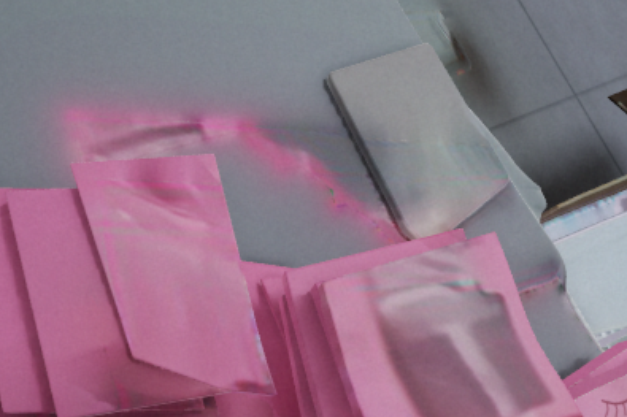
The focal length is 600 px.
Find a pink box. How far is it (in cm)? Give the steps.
Position in the image: (440, 373)
Opposite edges: (343, 385), (529, 326)
Size in pixels = √((529 - 343)² + (385 - 326)²) = 195 px
Actual size ≈ 16.2 cm
Depth = focal length × actual size / size in pixels = 600 × 16.2 / 195 = 49.8 cm
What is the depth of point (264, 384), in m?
0.490
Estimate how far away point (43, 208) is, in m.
0.521
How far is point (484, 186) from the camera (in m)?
0.650
